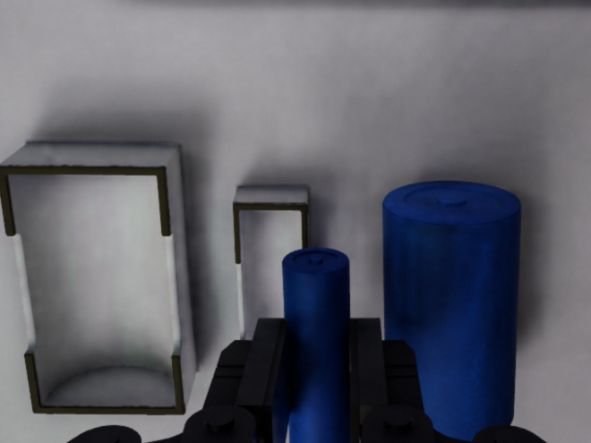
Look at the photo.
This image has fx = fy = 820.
Can you tell how far the surface at x=66, y=376 is from the camera? Report lengths in millimetres. Reply in plain English.
Looking through the camera, the surface at x=66, y=376 is about 226 mm away.
I wonder if the surface at x=192, y=393 is further away from the camera than the surface at x=284, y=23.
Yes
How much distance separates the camera from the surface at x=273, y=258? Report lengths in millimetres. Reply in plain English.
The surface at x=273, y=258 sits 218 mm from the camera.
depth from camera for the surface at x=59, y=333
Report lengths in millimetres. Reply in plain English.
In this image, the depth of the surface at x=59, y=333 is roughly 221 mm.
Find the distance between the surface at x=357, y=216 and the surface at x=284, y=23. Report lengths in millimetres. Reply in plain English.
Measured point to point, the surface at x=357, y=216 and the surface at x=284, y=23 are 52 mm apart.
